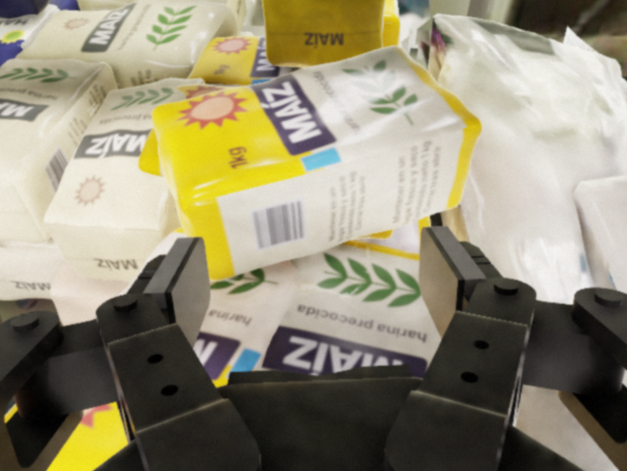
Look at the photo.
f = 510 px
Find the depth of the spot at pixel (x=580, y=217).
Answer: Roughly 376mm from the viewpoint.
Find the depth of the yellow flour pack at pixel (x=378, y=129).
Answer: Roughly 265mm from the viewpoint.
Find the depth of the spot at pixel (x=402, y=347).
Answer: Roughly 253mm from the viewpoint.
